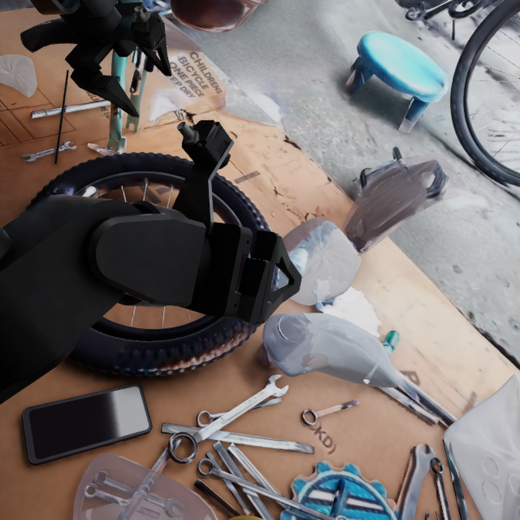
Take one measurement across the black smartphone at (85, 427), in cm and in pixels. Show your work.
Real span ≈ 7.7 cm
Endpoints: (77, 396), (92, 449)
Span in pixels = sqrt((92 - 77)^2 + (449 - 396)^2) = 55 px
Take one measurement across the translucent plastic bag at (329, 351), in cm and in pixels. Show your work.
Real span ≈ 10.5 cm
Endpoints: (327, 374), (333, 315)
Span in pixels = sqrt((333 - 327)^2 + (374 - 315)^2) = 59 px
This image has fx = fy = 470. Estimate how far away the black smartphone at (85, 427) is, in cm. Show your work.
Distance from the camera = focal length * real span / span in pixels = 470 * 7.7 / 55 = 65.8 cm
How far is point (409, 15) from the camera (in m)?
1.881
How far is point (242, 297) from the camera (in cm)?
33.8
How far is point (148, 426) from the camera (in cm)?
67.1
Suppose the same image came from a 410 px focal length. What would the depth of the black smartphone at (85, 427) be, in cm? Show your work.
Distance from the camera = focal length * real span / span in pixels = 410 * 7.7 / 55 = 57.4 cm
